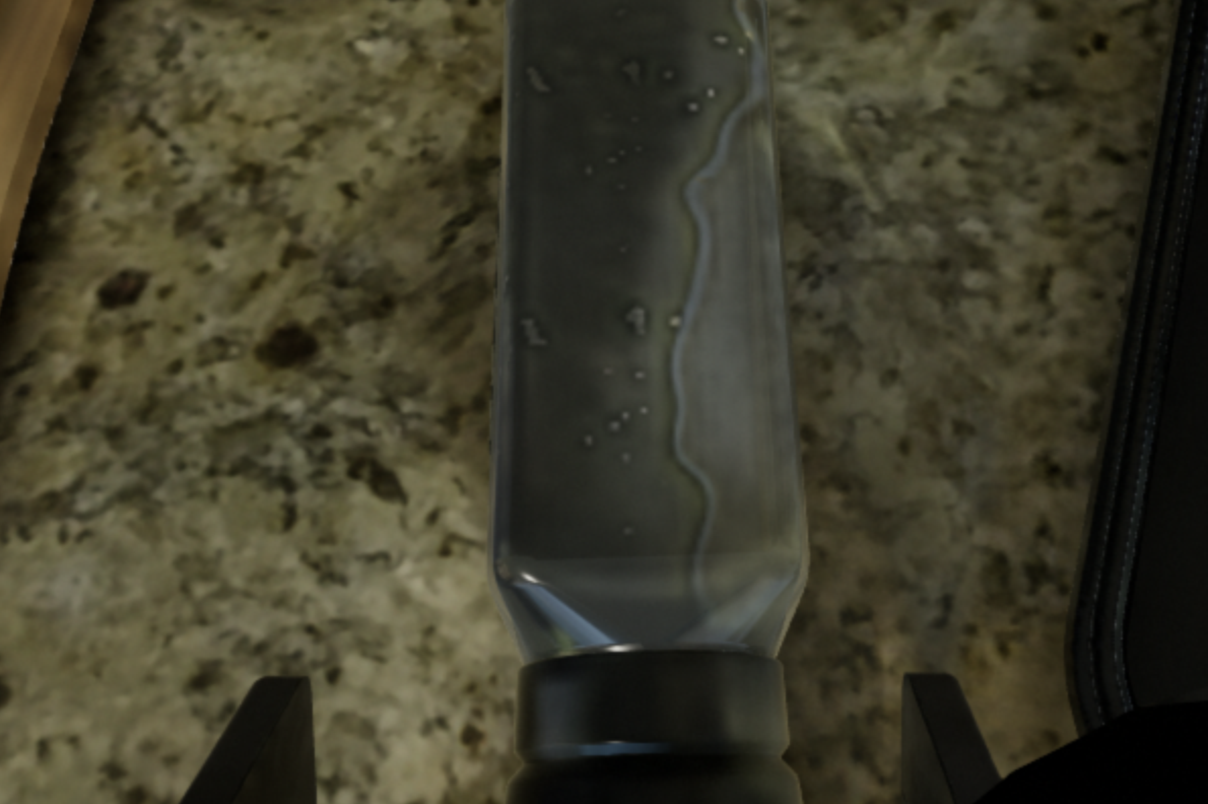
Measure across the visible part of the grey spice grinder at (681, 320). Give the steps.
True span ≈ 5.3 cm
Opposite edges: (493, 320), (791, 320)
Span in the image = 791 - 493 = 298 px
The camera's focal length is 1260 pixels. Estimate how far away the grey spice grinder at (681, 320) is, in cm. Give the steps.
Distance = focal length × true span / span in the image = 1260 × 5.3 / 298 = 22.4 cm
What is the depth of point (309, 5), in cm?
31.4
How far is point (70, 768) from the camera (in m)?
0.244
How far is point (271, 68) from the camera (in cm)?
30.7
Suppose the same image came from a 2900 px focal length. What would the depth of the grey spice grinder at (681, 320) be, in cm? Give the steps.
Distance = focal length × true span / span in the image = 2900 × 5.3 / 298 = 51.6 cm
